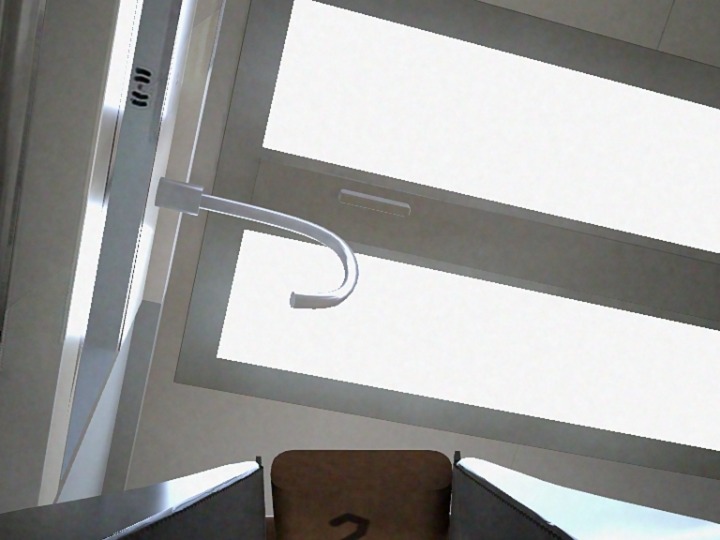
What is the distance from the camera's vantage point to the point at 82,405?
3.434 ft

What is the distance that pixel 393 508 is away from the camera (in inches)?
4.79

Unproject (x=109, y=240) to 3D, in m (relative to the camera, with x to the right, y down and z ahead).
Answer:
(-0.358, -0.042, 1.148)

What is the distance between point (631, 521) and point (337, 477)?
60 millimetres

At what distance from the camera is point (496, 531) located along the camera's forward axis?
0.087m

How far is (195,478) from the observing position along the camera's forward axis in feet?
0.334

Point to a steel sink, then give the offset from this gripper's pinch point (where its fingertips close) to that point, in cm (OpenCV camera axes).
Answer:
(159, 46), offset (-26.5, -33.3, 93.8)

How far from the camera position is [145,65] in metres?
1.073

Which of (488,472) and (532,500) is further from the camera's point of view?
(488,472)

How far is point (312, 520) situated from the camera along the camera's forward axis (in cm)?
12.3

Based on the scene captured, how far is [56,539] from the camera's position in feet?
0.194

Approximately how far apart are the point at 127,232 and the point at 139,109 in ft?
0.579

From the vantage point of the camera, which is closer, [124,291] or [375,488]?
[375,488]

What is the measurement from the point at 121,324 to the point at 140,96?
0.337 meters

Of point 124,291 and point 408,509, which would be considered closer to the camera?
point 408,509

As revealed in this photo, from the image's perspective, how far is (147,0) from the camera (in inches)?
41.22

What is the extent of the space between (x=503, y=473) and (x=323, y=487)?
30 mm

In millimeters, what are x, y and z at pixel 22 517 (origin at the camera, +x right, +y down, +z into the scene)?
(-29, 21, 69)
